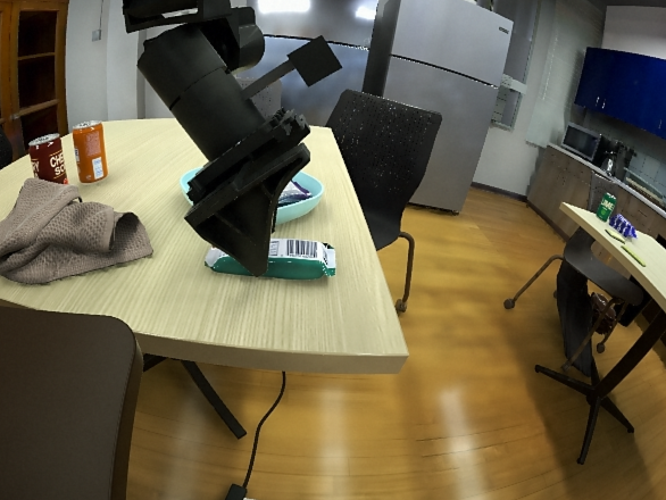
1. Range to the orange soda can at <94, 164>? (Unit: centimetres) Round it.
around 38 cm
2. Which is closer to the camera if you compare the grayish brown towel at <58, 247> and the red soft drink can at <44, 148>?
the grayish brown towel
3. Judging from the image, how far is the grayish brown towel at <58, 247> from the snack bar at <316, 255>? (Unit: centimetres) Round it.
around 28 cm
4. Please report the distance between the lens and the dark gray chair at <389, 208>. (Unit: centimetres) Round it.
around 109 cm
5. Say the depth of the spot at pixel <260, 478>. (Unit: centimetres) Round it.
around 64 cm
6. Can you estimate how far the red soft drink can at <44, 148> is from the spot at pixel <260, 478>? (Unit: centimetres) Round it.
around 88 cm
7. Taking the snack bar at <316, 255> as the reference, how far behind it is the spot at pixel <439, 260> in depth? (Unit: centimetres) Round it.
around 144 cm
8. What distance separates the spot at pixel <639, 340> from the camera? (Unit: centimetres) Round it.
around 73 cm
